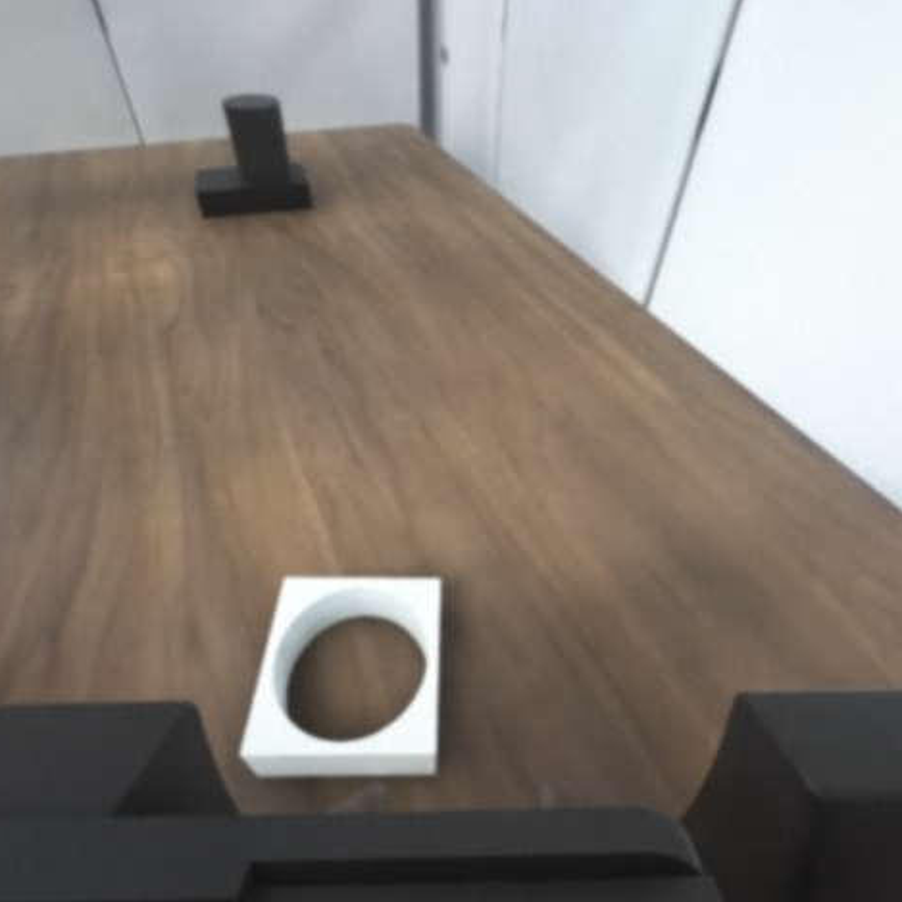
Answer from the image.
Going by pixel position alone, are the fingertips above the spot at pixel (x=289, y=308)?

No.

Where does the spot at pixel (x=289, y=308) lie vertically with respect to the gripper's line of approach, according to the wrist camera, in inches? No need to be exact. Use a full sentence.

The TCP, moving up or down in the tool frame to center on the spot at pixel (x=289, y=308), needs to go 4 inches up.

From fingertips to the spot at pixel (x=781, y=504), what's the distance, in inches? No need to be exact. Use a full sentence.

The straight-line distance between the gripper tips and the spot at pixel (x=781, y=504) is 11 inches.

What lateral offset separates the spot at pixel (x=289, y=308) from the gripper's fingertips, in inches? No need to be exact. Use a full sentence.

To be in line with the spot at pixel (x=289, y=308), the fingertips should slide 6 inches to the left.

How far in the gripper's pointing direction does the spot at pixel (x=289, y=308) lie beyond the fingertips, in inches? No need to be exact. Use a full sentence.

Measured along the approach axis, the fingertips are short of the spot at pixel (x=289, y=308) by 14 inches.

